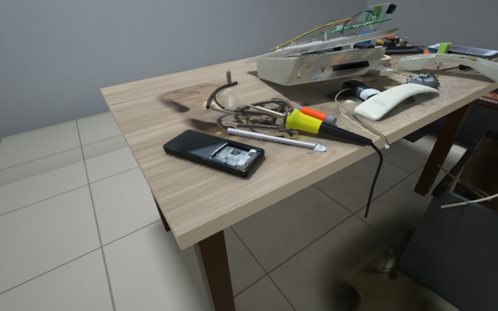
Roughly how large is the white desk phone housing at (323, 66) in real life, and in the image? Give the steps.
Actual size ≈ 25.9 cm
Edges: (258, 73), (378, 61)
Size in the image = sqrt((378 - 258)^2 + (73 - 61)^2) = 121 px
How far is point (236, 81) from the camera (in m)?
0.599
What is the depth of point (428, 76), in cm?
55.1
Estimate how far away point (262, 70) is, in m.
0.590
